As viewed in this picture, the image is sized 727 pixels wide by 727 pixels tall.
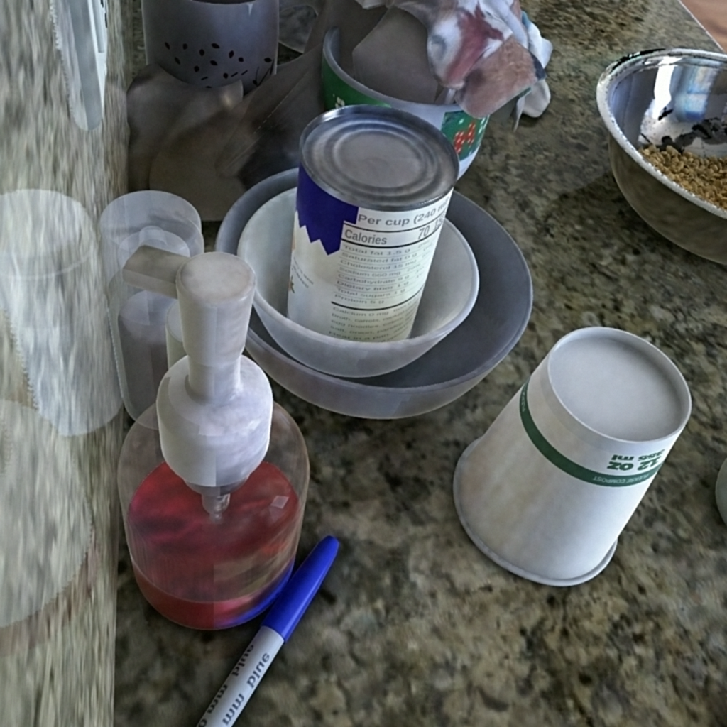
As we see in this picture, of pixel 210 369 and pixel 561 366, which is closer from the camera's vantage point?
pixel 210 369

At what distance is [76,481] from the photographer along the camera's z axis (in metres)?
0.225

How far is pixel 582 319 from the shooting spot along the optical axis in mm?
482

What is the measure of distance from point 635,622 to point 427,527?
4.32 inches

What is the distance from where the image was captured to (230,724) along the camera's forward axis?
0.290 metres

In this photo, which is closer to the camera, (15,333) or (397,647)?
(15,333)

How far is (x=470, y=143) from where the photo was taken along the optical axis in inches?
19.12

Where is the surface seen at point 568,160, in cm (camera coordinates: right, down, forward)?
(16.8, -16.7, 59.7)

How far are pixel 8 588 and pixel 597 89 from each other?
52.4 cm

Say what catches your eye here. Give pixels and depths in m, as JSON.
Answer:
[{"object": "food can", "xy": [386, 231], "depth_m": 0.324}, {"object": "white cup", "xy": [581, 481], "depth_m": 0.304}, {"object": "marker pen", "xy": [260, 644], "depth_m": 0.307}, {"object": "clear pump bottle", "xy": [235, 551], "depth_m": 0.259}]

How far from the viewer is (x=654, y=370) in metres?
0.320

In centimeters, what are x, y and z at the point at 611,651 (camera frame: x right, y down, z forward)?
(11.7, 13.6, 34.3)

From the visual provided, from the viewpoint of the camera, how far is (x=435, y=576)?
352 mm

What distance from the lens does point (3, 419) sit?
141 millimetres

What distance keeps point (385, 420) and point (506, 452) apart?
0.093 meters

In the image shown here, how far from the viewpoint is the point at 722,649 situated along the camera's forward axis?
352 mm

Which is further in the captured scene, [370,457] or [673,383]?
[370,457]

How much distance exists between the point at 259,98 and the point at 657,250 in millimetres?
308
